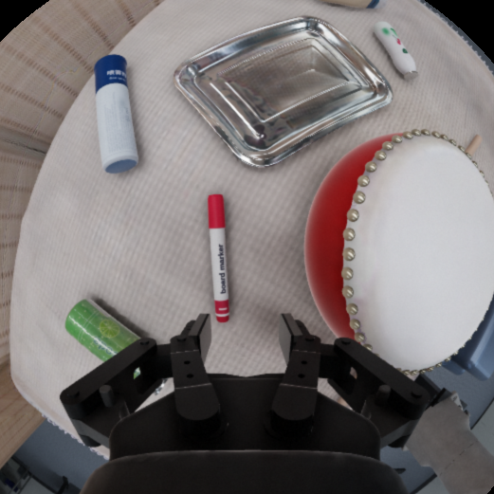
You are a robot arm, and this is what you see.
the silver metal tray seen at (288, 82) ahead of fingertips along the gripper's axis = 116 mm
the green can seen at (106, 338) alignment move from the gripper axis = 160 mm left, then 53 mm down
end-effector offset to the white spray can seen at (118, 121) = 140 mm left, then 196 mm up, then 77 mm forward
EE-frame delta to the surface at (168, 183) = 89 mm left, then 122 mm up, then 117 mm forward
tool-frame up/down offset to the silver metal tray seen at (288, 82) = 263 mm up
